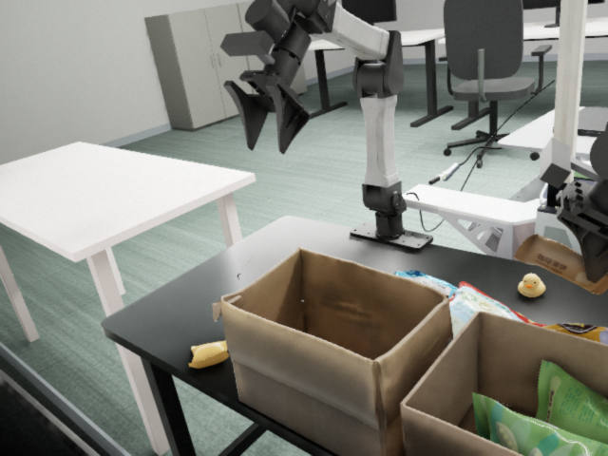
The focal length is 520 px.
The distance from the camera to the yellow packet @ [211, 358] is 905 mm.
Comparing how far point [502, 354] and point [233, 257] are from the camera, the nearer is point [502, 354].
Point [389, 91] is at a depth of 1082 mm.
